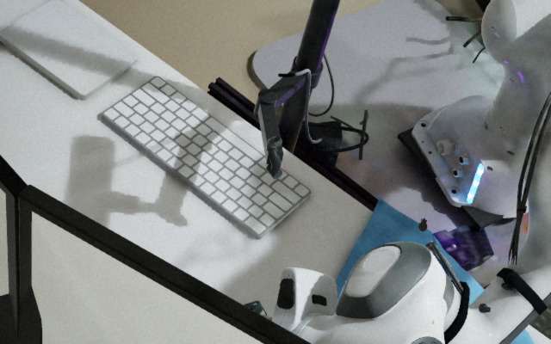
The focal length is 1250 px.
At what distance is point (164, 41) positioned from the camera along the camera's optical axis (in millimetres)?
2039

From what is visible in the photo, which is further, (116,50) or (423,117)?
(423,117)

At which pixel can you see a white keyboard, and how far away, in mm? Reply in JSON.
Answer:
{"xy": [244, 194], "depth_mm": 1611}

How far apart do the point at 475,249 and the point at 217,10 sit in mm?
611

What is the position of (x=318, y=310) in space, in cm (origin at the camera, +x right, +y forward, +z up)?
(4.3, 125.2, -13.9)

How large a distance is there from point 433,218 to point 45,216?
109.6 cm

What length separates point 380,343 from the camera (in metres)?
1.146

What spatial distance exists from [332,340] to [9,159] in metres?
0.593

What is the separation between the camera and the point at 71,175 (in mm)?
1590

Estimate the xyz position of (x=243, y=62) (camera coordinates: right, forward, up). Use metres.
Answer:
(-0.053, 2.040, 0.180)

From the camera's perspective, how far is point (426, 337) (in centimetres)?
114.5

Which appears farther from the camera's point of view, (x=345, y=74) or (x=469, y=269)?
(x=345, y=74)

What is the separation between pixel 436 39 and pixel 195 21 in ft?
1.371

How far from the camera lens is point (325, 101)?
200.0 centimetres

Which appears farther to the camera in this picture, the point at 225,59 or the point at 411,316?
the point at 225,59

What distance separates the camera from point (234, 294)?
1.519 meters

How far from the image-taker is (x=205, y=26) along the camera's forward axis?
6.815 feet

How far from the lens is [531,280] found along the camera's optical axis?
1.268 meters

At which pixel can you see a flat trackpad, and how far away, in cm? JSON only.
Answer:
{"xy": [61, 58], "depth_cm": 170.0}
